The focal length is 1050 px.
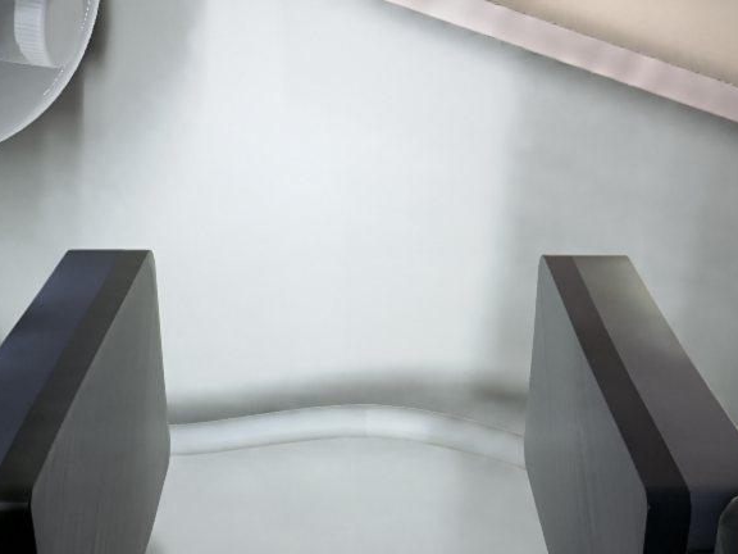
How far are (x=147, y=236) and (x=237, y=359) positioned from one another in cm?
3.8

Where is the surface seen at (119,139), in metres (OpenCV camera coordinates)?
(-0.060, -0.033, 0.250)

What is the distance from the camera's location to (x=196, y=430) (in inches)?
9.62

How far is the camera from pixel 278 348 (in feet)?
0.854

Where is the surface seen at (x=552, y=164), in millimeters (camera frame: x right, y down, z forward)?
(41, -25, 236)

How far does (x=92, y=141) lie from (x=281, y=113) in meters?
0.047

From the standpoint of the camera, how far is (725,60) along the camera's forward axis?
8.63 inches

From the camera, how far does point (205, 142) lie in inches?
9.73

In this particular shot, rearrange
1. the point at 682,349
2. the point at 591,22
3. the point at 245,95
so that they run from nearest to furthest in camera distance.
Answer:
the point at 682,349 < the point at 591,22 < the point at 245,95

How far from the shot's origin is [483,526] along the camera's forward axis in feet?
0.874

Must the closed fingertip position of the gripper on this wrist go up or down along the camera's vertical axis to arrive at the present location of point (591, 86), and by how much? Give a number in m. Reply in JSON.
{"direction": "up", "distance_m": 0.048}

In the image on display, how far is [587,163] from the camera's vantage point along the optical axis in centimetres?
23.5

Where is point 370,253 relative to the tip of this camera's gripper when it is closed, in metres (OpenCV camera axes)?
(0.002, -0.012, 0.153)

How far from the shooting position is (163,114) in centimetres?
24.7

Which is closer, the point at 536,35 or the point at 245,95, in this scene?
the point at 536,35

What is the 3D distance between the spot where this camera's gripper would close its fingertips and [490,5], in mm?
122

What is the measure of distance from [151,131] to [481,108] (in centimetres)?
7.8

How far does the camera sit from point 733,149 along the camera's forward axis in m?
0.229

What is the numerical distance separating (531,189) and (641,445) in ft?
0.592

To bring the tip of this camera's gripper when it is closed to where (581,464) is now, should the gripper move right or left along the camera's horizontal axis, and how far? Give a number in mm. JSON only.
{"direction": "right", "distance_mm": 17}

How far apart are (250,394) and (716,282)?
0.379ft

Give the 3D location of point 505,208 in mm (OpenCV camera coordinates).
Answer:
(31, -16, 241)

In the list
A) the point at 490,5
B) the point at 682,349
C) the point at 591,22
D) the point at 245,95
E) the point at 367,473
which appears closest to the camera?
the point at 682,349

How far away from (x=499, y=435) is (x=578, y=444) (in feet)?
0.509

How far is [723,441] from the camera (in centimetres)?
6.2

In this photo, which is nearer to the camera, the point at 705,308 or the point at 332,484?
the point at 705,308
